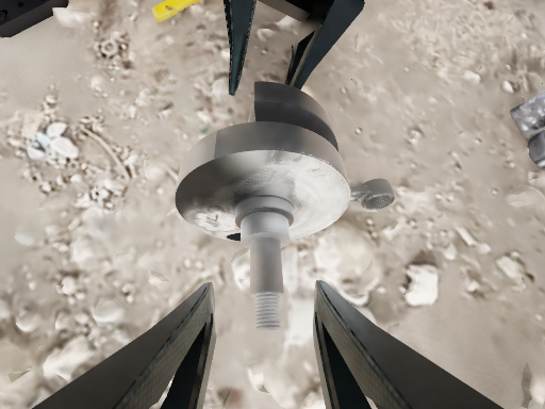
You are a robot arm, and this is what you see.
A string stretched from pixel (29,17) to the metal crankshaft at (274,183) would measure 11.0 inches.
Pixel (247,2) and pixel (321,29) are 1.9 inches apart.
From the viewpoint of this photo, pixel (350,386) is 2.8 inches away.
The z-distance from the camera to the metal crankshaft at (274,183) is 4.1 inches.
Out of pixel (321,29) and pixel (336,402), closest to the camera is pixel (336,402).
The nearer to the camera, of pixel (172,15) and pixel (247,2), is pixel (247,2).
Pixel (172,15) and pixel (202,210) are 7.9 inches apart.
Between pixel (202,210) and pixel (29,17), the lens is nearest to pixel (202,210).
